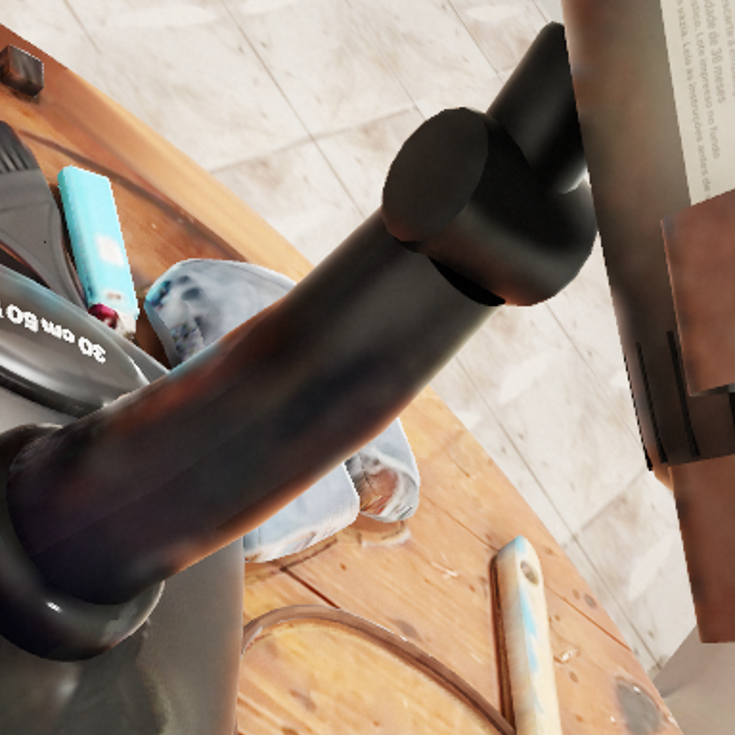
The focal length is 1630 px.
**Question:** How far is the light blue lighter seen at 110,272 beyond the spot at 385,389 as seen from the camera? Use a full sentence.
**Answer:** The front-to-back separation from the spot at 385,389 back to the light blue lighter seen at 110,272 is 9.0 inches.

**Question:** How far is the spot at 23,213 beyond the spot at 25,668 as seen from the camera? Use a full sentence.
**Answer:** The front-to-back separation from the spot at 25,668 back to the spot at 23,213 is 6.1 inches.

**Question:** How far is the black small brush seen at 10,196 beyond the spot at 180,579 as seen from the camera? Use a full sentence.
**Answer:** The front-to-back separation from the spot at 180,579 back to the black small brush seen at 10,196 is 3.3 inches.

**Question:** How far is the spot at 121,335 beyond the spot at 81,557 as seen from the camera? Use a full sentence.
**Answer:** The front-to-back separation from the spot at 81,557 back to the spot at 121,335 is 6.3 inches.

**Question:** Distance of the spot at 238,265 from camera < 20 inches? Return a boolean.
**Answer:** False

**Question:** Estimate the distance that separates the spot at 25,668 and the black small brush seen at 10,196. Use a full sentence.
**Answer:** In the real scene, the spot at 25,668 and the black small brush seen at 10,196 are separated by 8.7 inches, point to point.

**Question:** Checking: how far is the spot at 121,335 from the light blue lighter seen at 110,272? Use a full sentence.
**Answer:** A string stretched from the spot at 121,335 to the light blue lighter seen at 110,272 would measure 1.3 inches.

